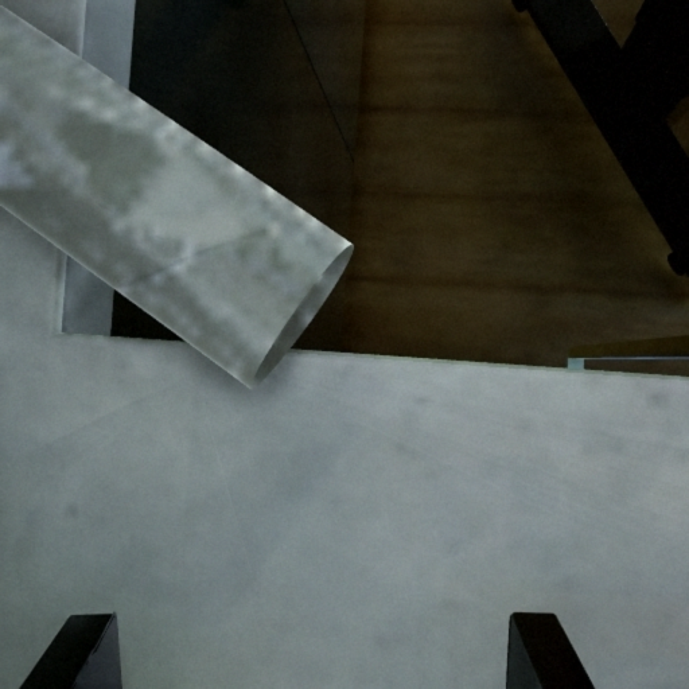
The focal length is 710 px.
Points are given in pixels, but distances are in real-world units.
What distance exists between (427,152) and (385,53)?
175mm

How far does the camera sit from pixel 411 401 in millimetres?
203

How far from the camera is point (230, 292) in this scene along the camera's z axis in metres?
0.17

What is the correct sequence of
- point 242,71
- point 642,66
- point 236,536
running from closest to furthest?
point 236,536 < point 242,71 < point 642,66

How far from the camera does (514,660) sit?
0.10 meters

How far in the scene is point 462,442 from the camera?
20.1 centimetres

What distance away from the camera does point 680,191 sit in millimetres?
1009

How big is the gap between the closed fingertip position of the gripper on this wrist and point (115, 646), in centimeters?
3.1

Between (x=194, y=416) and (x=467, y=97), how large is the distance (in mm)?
1016

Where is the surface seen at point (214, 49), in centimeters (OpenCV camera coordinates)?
(-7.3, -16.6, 39.8)

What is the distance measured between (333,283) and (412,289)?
915 millimetres

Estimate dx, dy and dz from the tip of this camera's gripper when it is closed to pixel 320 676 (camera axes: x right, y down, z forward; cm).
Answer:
(-0.2, 4.6, 9.0)

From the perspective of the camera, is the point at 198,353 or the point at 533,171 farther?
the point at 533,171

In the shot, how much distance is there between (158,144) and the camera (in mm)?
182

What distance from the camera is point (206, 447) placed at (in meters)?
0.21

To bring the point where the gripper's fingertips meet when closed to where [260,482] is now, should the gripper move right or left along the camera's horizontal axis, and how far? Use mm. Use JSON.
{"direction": "left", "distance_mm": 20}

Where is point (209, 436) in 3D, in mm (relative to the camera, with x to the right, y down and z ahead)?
(-40, 27, 210)

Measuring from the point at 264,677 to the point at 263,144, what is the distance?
39.3 centimetres

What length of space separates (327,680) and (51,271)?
14.8 centimetres

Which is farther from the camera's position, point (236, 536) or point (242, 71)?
point (242, 71)

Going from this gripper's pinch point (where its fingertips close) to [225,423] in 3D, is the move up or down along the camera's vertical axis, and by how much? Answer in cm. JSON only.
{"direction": "up", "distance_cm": 2.7}

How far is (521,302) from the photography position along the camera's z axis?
109.3cm

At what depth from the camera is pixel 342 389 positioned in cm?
20.6

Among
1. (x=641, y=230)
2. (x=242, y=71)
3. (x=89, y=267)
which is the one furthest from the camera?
(x=641, y=230)

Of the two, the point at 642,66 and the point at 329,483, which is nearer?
the point at 329,483

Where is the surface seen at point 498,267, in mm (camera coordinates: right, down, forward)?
(239, -120, 1098)

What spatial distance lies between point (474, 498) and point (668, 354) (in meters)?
0.18
